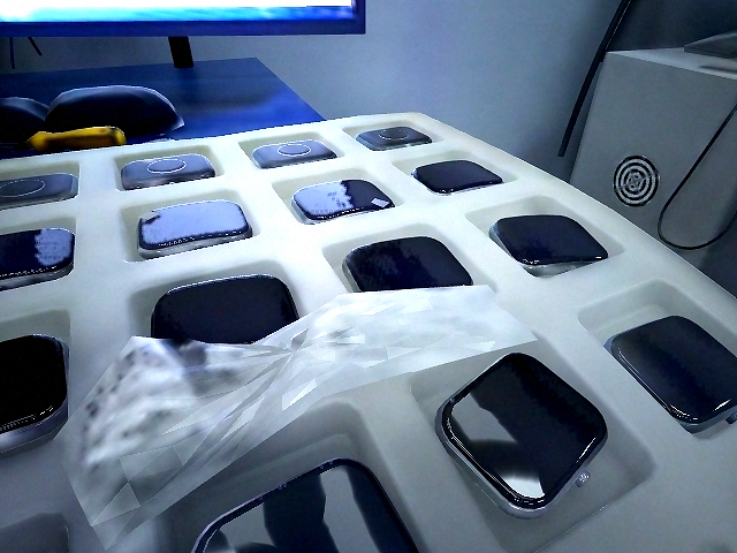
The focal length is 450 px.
**Question:** What depth does the camera see the crumpled translucent strip at column 160, row 439 at in cm? A rough figure will do.
**Answer:** 11 cm

**Question:** Please verify whether the lens is less than 33 cm from the surface at column 574, row 486.
**Answer:** yes

**Question:** Based on this photo, what's the distance between the surface at column 454, row 500 and the crumpled translucent strip at column 160, row 439 in cm? A rough figure will do.
**Answer:** 8 cm

